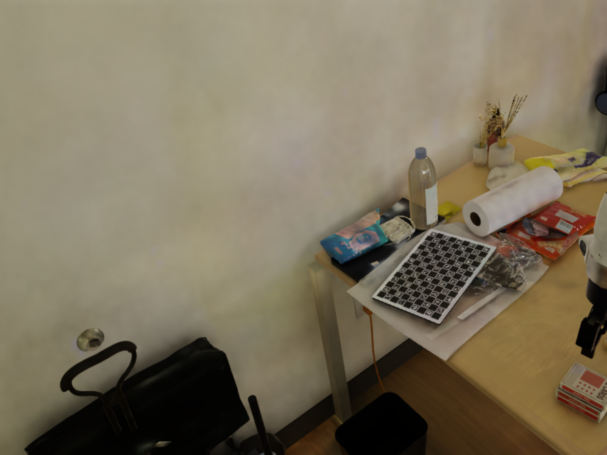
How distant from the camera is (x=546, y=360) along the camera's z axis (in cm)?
127.1

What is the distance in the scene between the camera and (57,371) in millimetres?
1373

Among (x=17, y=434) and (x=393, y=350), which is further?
(x=393, y=350)

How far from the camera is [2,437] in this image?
1364mm

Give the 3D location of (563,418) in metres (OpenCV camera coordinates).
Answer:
(0.526, 0.386, 1.157)

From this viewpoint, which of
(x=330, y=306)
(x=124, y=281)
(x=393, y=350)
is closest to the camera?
(x=124, y=281)

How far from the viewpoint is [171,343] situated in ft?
5.05

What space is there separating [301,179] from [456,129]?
0.60m

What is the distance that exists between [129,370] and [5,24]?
741 millimetres

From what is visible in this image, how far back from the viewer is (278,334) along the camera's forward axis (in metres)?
1.78

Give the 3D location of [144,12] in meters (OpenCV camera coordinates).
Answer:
(-0.314, -0.425, 1.130)

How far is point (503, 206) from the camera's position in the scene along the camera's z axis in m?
1.57

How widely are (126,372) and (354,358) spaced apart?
0.99 metres

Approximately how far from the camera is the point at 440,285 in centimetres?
146.0

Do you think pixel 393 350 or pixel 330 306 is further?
pixel 393 350

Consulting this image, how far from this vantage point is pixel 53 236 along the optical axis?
122.2 cm

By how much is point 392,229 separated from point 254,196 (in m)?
0.43
